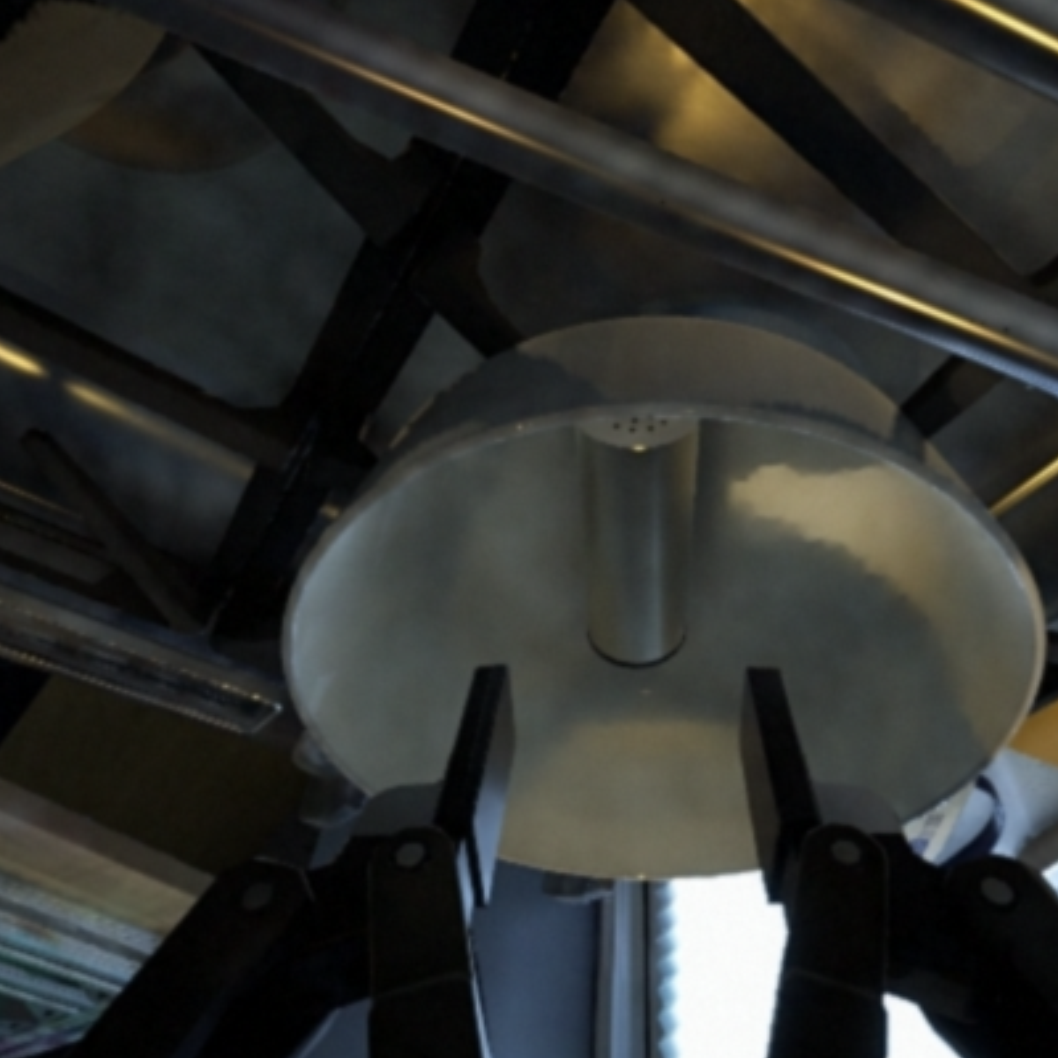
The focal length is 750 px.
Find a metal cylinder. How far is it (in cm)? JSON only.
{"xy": [636, 458], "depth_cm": 17.2}
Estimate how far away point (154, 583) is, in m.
0.25
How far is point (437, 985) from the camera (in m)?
0.09
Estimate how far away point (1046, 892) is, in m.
0.10
